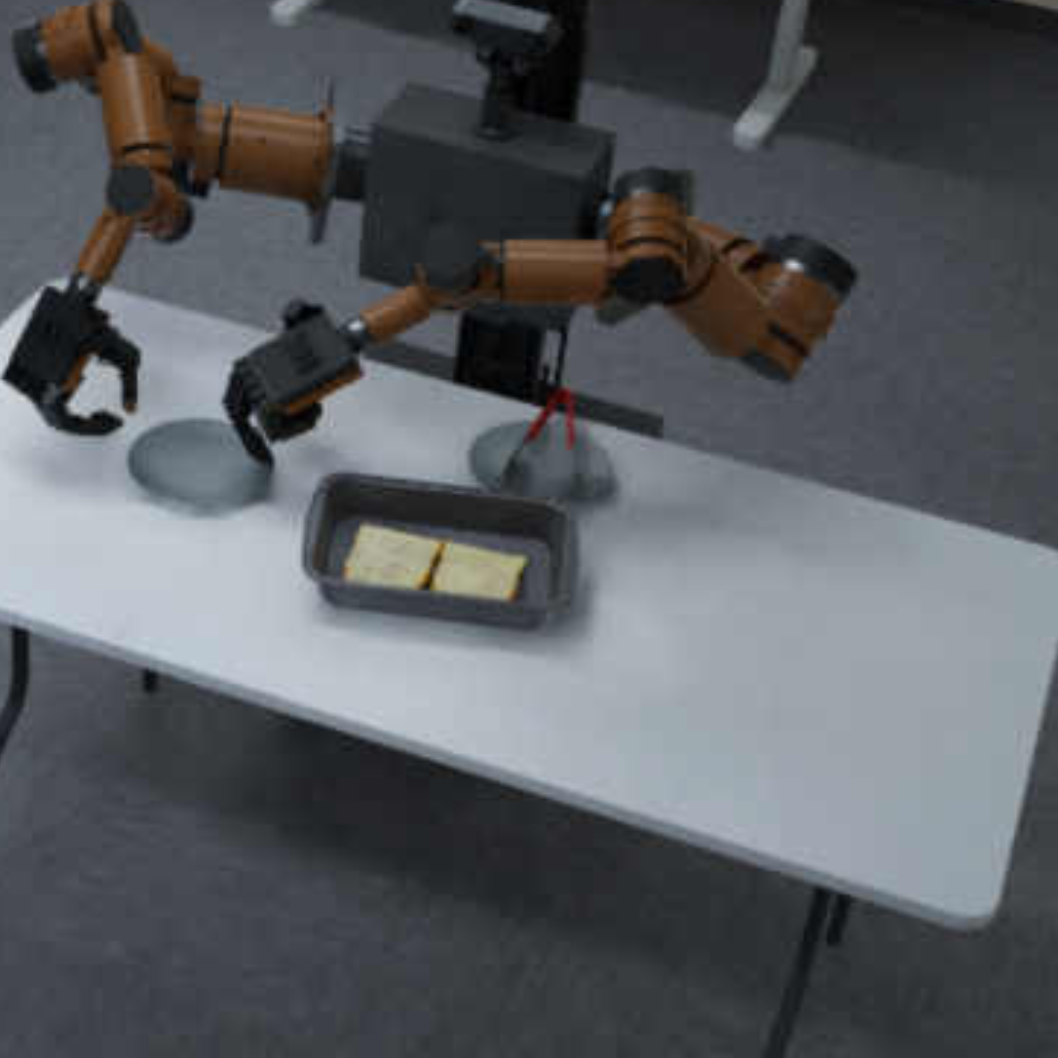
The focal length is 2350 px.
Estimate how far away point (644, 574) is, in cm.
313.5
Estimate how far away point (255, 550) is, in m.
3.122
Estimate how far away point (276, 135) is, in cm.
355.3
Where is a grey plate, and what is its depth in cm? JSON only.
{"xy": [194, 457], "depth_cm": 327.3}
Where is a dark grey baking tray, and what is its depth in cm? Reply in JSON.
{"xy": [387, 507], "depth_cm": 317.7}
